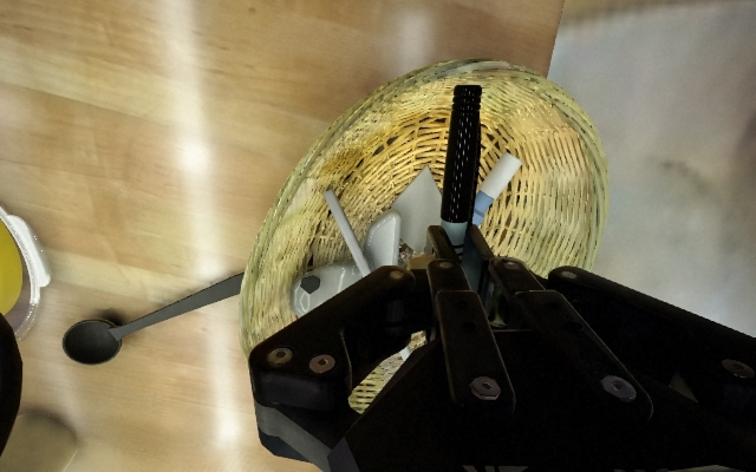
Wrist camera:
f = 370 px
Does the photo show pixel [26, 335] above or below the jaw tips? In the photo, pixel [26, 335] is below the jaw tips.
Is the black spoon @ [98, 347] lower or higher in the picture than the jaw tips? In the picture, the black spoon @ [98, 347] appears lower than the jaw tips.
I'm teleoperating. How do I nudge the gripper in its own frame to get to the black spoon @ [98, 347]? Head 24.4 centimetres to the left, 11.6 centimetres down and 6.4 centimetres forward.
